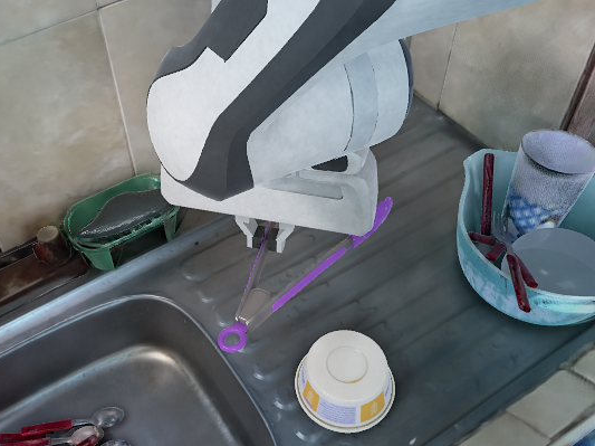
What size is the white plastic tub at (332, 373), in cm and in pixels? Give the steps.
Physical size ≈ 10.8 cm
Opposite edges: (310, 347), (381, 419)
Apparent size = √((381 - 310)² + (419 - 347)²) = 101 px
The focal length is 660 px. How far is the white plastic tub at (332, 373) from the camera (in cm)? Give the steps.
Distance = focal length · physical size / apparent size = 660 · 10.8 / 101 = 70.6 cm
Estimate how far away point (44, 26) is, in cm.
69.4
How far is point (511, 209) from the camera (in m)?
0.82
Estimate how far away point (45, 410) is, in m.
0.87
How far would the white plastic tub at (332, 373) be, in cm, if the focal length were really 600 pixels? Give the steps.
Distance = focal length · physical size / apparent size = 600 · 10.8 / 101 = 64.2 cm
